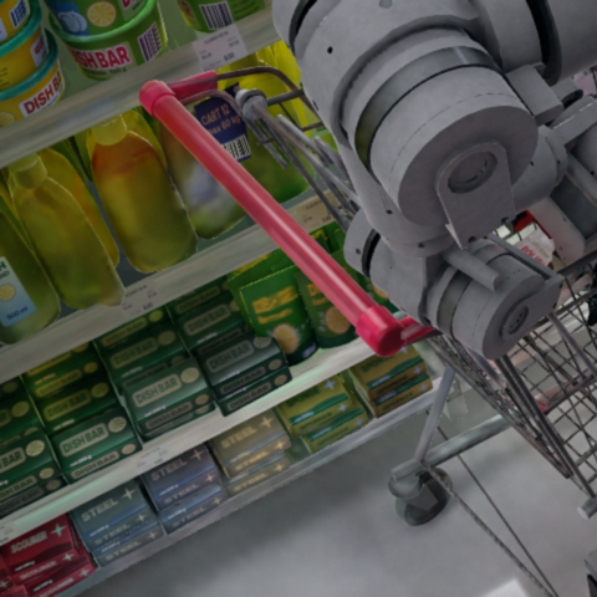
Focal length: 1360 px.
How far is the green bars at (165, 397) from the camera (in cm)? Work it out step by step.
True size ≈ 7.7 cm
Edges: (154, 374), (179, 426)
Size in pixels = √((179 - 154)² + (426 - 374)²) = 58 px
Distance = focal length × true size / size in pixels = 1360 × 7.7 / 58 = 180.6 cm
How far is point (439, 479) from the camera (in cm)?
196.2
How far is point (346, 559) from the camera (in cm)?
209.1
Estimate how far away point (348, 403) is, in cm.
194.7
